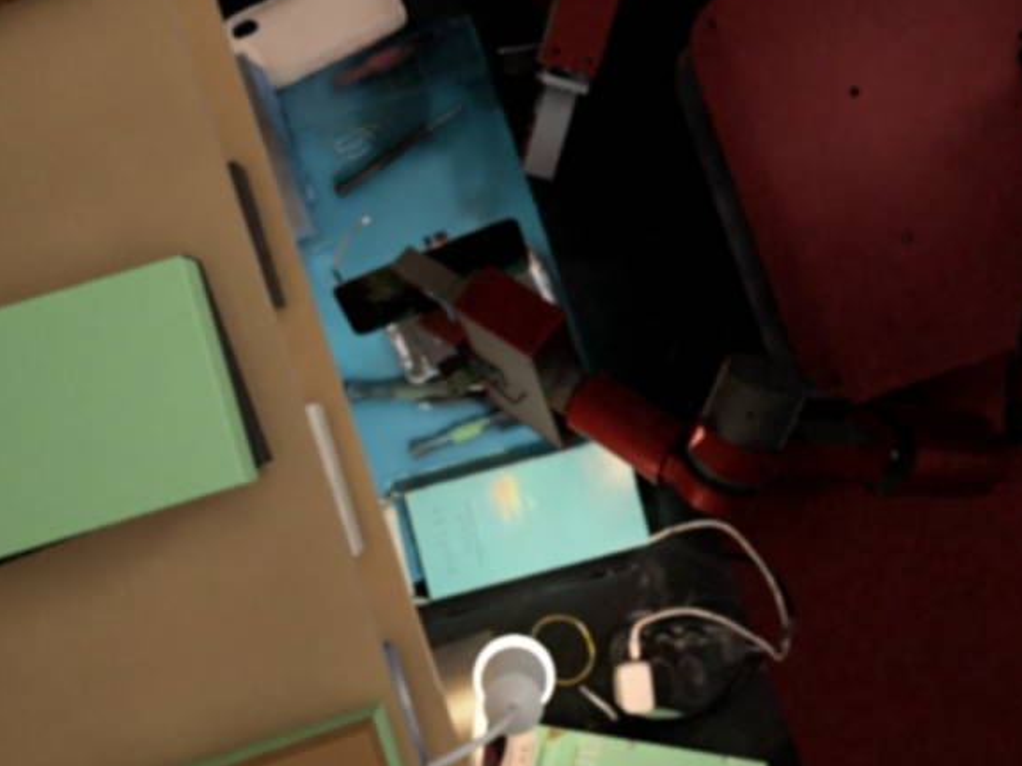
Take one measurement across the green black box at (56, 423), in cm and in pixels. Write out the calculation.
True size ≈ 10.1 cm
Endpoints: (21, 301), (88, 531)
Apparent size = √((88 − 21)² + (531 − 301)²) = 240 px
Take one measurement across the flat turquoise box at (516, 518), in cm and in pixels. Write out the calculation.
True size ≈ 20.1 cm
Endpoints: (417, 545), (636, 487)
Apparent size = √((636 − 417)² + (545 − 487)²) = 227 px
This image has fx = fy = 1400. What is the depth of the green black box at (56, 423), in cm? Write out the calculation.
Distance from the camera = focal length × true size / apparent size = 1400 × 10.1 / 240 = 58.9 cm
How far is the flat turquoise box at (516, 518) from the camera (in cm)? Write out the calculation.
Distance from the camera = focal length × true size / apparent size = 1400 × 20.1 / 227 = 124.0 cm
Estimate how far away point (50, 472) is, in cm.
58.9
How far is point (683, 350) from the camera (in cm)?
182.2
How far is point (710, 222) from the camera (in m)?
2.07
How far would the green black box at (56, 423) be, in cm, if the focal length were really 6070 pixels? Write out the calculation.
Distance from the camera = focal length × true size / apparent size = 6070 × 10.1 / 240 = 255.4 cm
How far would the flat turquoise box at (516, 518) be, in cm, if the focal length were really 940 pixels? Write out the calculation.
Distance from the camera = focal length × true size / apparent size = 940 × 20.1 / 227 = 83.2 cm
